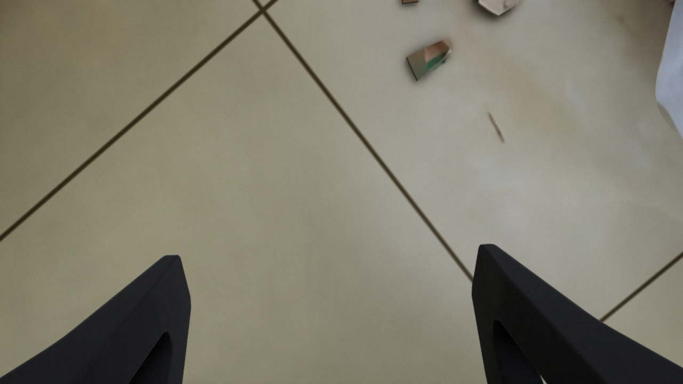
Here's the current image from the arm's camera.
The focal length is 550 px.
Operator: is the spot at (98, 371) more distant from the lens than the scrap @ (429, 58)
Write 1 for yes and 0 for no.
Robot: 0
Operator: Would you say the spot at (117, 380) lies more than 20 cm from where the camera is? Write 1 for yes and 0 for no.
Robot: 0
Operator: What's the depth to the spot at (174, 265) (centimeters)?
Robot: 10.3 cm
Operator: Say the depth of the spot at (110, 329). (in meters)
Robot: 0.078 m
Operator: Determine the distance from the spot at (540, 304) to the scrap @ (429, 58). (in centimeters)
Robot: 40.8 cm
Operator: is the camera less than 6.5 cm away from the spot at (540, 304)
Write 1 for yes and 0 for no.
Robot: 0
